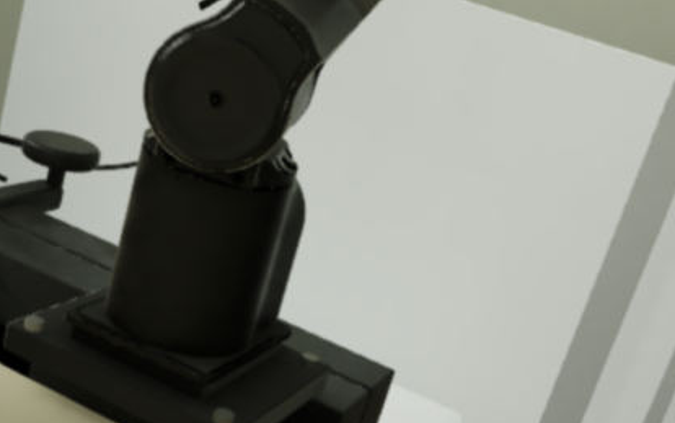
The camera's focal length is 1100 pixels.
is the point at (312, 77) further away than 100 centimetres from cam Answer: No.
How far is the point at (279, 169) from where the picture was taken? Answer: It's roughly 49.0 centimetres from the lens.
Find the distance between the point at (284, 244) and the camera. Answer: Roughly 53.4 centimetres from the viewpoint.
Between the point at (170, 227) and the point at (5, 198), what's closest to the camera? Answer: It looks like the point at (170, 227) is nearer.
Looking at this photo, what's the depth of the point at (271, 75)? Answer: The depth is 44.4 centimetres.
